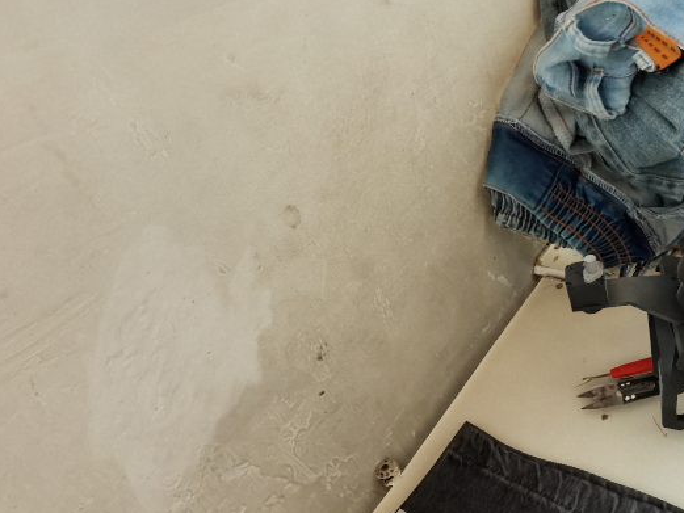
What is the depth value of point (296, 21)?
Approximately 0.405 metres.

Of the two, point (680, 295) and point (5, 20), which one is farther back?
Point (680, 295).

What's the depth to point (328, 268)?
Approximately 0.466 metres.

Determine whether point (311, 370) is positioned at a distance of less than 0.7 metres from the camera. Write 1 for yes and 0 for no.
1

What is the distance between the camera and point (357, 104)?
Approximately 0.455 metres.

Determine the distance from point (233, 350) to point (311, 370).
Approximately 0.073 metres.

